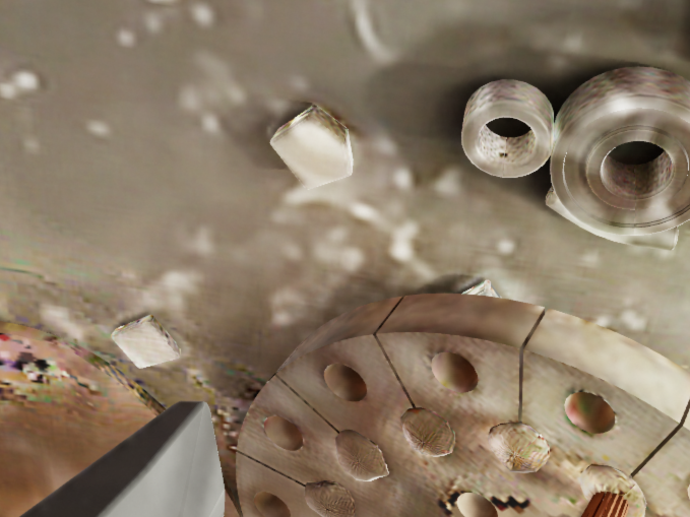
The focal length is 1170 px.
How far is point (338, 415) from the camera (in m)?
0.231
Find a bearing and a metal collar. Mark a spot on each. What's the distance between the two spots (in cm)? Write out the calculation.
Bearing: pixel (635, 201), depth ≈ 20.7 cm
Metal collar: pixel (535, 115), depth ≈ 19.9 cm
Gap in the image plane ≈ 2.3 cm
Depth gap = 20.7 − 19.9 = 0.8 cm
Straight-line distance = √(gap in the image plane² + depth gap²) = √(2.3² + 0.8²) = 2.4 cm
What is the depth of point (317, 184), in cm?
21.4
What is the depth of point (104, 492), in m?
0.092
